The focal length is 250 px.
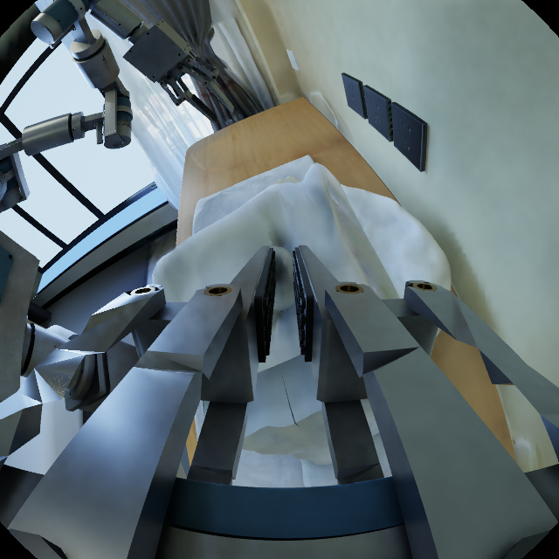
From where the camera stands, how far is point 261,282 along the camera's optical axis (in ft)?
0.246

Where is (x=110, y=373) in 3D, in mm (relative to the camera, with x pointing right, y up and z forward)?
(-326, -181, 393)

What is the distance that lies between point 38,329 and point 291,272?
1.517 ft

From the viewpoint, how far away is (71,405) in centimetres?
34.7

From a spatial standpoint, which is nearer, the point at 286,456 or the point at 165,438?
the point at 165,438

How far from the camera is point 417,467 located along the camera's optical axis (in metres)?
0.013

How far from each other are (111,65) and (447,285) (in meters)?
0.700

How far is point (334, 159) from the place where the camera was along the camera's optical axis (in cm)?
62.2

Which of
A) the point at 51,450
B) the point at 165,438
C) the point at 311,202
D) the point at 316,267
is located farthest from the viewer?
the point at 51,450

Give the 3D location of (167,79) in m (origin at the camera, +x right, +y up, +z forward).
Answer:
(-0.190, 0.340, 0.308)

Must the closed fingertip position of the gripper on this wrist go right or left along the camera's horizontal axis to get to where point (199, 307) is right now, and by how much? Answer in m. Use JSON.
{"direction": "left", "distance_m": 0.017}

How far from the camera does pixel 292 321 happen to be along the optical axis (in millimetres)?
130

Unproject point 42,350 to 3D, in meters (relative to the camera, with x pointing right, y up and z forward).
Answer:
(-0.395, -0.118, 0.282)

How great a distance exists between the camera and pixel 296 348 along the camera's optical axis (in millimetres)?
127

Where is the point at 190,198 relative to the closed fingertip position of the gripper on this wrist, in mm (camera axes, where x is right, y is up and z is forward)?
(-282, 248, 611)

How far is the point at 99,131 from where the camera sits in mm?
397

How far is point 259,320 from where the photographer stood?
6.5cm

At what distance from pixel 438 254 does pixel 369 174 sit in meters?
0.328

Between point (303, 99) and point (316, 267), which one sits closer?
point (316, 267)

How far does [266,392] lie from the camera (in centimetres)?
16.1

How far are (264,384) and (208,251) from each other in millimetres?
97

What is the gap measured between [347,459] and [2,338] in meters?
0.418

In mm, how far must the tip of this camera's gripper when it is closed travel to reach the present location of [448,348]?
358

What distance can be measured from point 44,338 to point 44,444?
1263mm

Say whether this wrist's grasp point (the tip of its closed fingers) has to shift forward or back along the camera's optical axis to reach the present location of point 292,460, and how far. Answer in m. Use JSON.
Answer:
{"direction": "forward", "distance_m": 0.191}

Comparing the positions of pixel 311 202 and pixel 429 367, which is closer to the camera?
pixel 429 367

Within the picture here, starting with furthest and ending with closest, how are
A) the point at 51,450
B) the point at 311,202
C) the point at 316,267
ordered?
the point at 51,450, the point at 311,202, the point at 316,267
